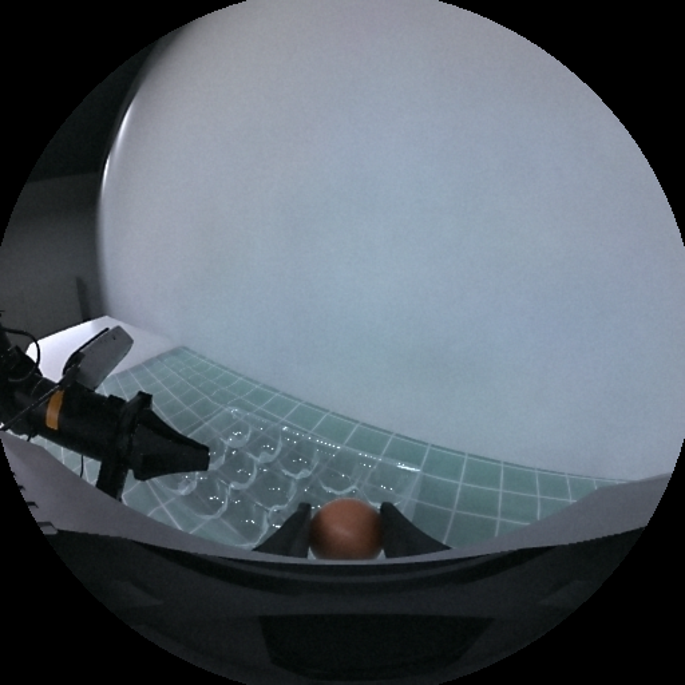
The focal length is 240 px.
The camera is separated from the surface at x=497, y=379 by 20.9 centimetres.
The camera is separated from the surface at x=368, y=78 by 16.1 centimetres.
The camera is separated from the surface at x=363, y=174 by 21.4 centimetres.
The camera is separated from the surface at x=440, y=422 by 25.6 centimetres.
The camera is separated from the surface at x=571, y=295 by 14.8 centimetres.
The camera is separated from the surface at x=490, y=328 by 20.1 centimetres.
